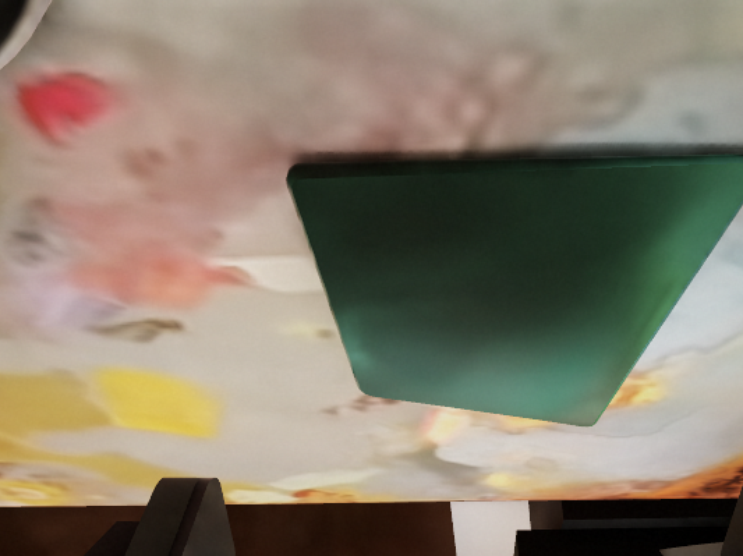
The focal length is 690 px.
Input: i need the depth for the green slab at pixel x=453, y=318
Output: 12.4cm or so.
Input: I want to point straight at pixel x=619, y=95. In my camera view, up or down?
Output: Go up to aim at pixel x=619, y=95.
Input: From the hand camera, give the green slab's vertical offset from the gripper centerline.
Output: 0.9cm up relative to the gripper axis.
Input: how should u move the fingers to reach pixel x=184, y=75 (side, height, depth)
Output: Approximately 3.7cm to the left, 5.7cm up and 2.0cm forward.
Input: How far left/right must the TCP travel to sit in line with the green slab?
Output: It's 0.3cm to the left.
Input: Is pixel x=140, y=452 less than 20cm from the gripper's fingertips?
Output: Yes
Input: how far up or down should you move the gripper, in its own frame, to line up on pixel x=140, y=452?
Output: The gripper's vertical error to pixel x=140, y=452, expressed in its own frame, is 5.1cm down.
